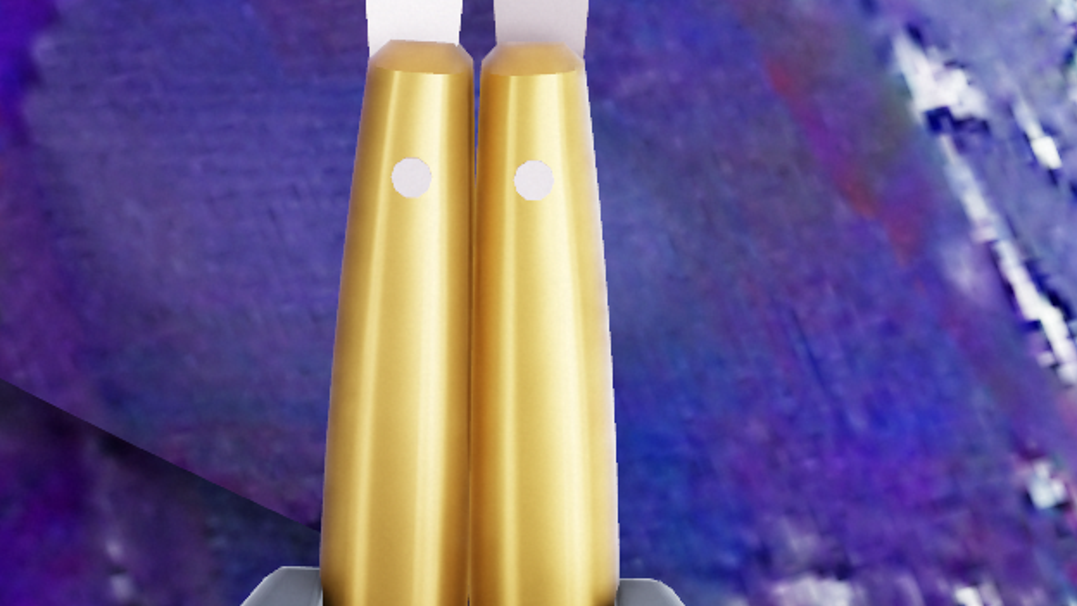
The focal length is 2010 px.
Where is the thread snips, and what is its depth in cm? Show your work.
Location: (516, 510)
Endpoints: (323, 511), (617, 511)
Size in the image = 617 - 323 = 294 px
True size ~ 1.6 cm
Depth = focal length * true size / size in the image = 2010 * 1.6 / 294 = 10.9 cm
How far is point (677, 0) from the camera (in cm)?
14.8
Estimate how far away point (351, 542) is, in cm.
10.7
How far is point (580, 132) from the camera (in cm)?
9.9
